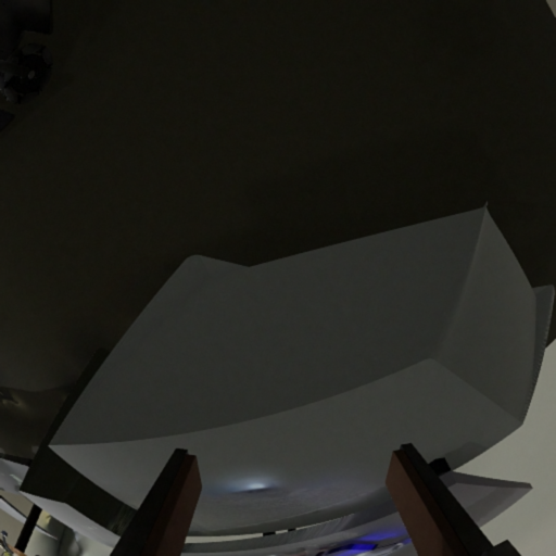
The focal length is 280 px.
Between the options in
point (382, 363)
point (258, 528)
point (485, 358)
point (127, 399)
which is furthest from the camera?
point (258, 528)

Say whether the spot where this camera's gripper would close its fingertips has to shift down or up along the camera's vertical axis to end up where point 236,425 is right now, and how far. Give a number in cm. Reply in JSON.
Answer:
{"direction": "down", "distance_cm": 5.0}

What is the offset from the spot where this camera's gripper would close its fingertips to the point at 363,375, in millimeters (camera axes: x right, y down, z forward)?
(56, 10, 118)

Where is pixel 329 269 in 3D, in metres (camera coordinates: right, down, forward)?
(0.057, -0.009, 0.312)

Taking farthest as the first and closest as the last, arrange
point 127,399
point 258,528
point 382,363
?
point 258,528 > point 127,399 > point 382,363

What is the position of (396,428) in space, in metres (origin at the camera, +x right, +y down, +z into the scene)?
(0.102, 0.129, 0.204)

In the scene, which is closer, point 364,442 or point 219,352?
point 364,442

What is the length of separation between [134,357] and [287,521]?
28.7 cm

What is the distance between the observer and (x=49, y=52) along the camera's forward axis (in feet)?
1.01

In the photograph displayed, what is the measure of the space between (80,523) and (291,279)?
18.82 inches

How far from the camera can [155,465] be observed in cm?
21.3

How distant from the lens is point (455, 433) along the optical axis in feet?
0.72

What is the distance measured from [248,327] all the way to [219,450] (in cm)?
12.2

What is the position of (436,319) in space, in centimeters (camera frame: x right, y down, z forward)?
(12.7, 3.4, 20.2)

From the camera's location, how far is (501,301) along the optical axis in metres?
0.26

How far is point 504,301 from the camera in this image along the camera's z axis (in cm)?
26.7

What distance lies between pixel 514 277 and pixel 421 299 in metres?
0.23

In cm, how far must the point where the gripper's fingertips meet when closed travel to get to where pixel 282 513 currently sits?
29.1

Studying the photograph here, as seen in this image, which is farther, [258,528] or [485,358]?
[258,528]

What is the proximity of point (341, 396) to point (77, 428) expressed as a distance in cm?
27.9

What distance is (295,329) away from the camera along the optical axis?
0.25 m

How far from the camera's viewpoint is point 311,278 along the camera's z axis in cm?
31.0

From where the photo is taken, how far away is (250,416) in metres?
0.19

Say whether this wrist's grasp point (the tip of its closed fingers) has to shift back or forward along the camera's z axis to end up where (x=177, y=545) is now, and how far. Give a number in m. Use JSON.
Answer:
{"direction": "back", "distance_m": 0.028}

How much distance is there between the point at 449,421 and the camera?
210mm

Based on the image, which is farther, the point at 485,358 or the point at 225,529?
the point at 225,529

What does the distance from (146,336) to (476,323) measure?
1.194 ft
